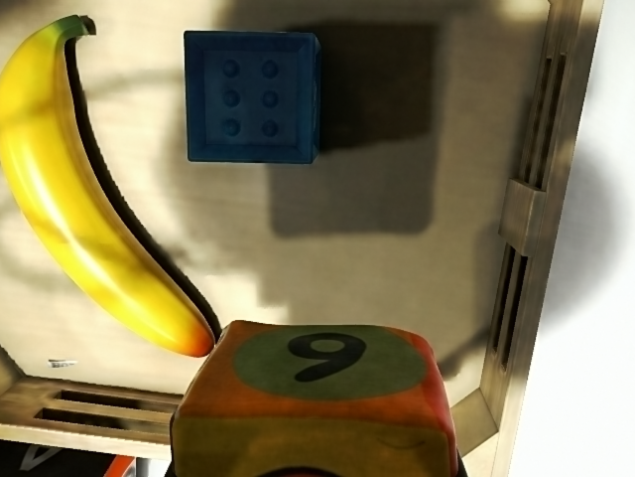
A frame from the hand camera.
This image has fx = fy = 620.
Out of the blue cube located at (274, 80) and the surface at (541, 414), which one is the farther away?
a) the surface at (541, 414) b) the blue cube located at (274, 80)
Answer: a)
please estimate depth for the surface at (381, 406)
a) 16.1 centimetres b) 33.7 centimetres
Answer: a)
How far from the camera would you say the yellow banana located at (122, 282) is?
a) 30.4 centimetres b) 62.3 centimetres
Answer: a)
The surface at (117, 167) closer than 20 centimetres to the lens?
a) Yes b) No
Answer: b)
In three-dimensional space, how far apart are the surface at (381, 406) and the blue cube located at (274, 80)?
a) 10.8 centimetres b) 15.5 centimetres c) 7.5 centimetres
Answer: b)
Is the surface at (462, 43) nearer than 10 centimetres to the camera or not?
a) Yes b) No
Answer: b)
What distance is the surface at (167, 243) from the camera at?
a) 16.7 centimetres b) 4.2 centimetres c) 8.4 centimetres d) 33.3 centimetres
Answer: d)
